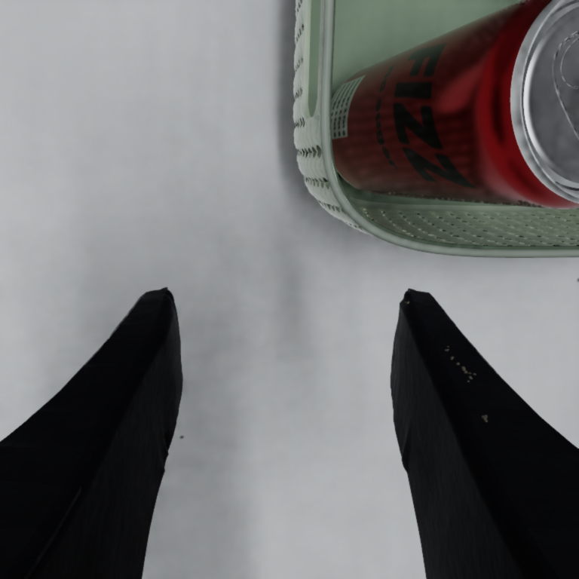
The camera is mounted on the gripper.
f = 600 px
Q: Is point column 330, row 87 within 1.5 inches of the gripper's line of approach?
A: yes
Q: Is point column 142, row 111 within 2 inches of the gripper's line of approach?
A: no
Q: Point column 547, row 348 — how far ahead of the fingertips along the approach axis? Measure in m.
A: About 0.162 metres, forward only.
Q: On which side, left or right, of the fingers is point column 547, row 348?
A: Right, that's it.
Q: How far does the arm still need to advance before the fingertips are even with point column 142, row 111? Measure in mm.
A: About 164 millimetres along the axis.
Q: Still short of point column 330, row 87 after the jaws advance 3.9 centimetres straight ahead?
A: yes
